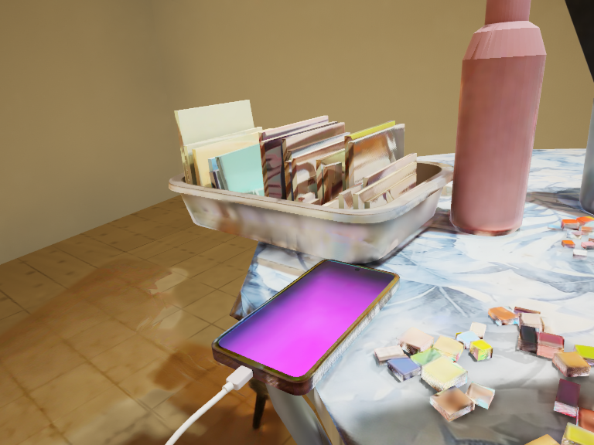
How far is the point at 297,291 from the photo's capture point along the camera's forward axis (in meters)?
0.36

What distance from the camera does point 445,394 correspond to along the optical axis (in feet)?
0.81

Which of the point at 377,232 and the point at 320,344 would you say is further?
the point at 377,232

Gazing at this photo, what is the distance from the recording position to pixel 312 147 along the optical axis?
1.602ft

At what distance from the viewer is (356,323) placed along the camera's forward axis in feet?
1.03

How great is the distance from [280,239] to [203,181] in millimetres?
149

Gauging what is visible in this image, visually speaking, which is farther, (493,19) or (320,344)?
(493,19)

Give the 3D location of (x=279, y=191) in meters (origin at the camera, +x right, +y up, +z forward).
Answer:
(-0.020, 0.035, 0.477)

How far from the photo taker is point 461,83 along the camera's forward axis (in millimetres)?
447

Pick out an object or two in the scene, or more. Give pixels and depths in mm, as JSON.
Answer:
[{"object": "tile slab", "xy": [274, 181], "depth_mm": 466}, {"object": "pink bottle", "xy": [486, 154], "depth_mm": 436}, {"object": "tile container", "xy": [390, 223], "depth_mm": 412}, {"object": "phone", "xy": [308, 318], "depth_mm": 322}]

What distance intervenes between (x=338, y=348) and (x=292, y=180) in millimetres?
195

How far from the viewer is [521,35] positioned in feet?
1.30

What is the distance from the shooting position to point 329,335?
0.30m

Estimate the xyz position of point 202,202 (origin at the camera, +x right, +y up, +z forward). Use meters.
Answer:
(-0.120, 0.026, 0.528)

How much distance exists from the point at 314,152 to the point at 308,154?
0.040 feet

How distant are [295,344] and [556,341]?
176 mm

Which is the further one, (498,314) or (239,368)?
(498,314)

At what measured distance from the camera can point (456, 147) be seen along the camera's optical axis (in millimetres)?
470
